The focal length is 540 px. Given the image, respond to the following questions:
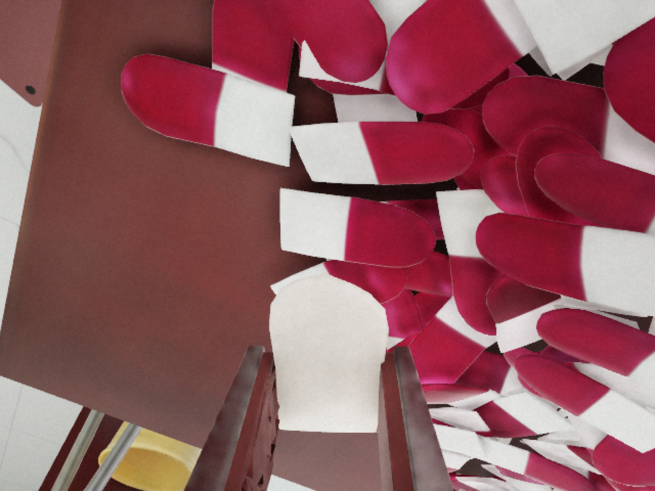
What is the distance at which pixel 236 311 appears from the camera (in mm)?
232

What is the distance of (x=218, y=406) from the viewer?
0.950ft

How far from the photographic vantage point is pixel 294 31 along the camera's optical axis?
14.0cm

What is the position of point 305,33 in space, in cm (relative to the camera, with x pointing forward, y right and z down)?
(13.9, -0.6, -5.4)

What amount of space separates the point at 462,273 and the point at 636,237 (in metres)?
0.059

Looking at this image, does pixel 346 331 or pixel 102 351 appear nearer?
pixel 346 331

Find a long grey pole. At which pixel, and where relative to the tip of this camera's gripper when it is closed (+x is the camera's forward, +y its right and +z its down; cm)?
(78,447), offset (64.9, -34.8, 25.0)

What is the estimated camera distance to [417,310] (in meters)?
0.200

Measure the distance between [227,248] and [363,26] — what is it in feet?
0.343

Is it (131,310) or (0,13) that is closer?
(131,310)

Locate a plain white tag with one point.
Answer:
(330, 369)

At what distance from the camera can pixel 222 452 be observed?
8.6 centimetres

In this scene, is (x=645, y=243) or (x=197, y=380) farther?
(x=197, y=380)

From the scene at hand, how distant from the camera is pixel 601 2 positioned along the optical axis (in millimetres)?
100

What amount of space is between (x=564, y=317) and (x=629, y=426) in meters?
0.056

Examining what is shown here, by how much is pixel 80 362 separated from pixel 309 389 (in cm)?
20.3

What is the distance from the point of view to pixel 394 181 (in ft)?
0.520

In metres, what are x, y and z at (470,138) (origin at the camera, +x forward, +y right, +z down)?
(0.147, 0.039, -0.029)

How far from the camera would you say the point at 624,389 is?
16.4 centimetres
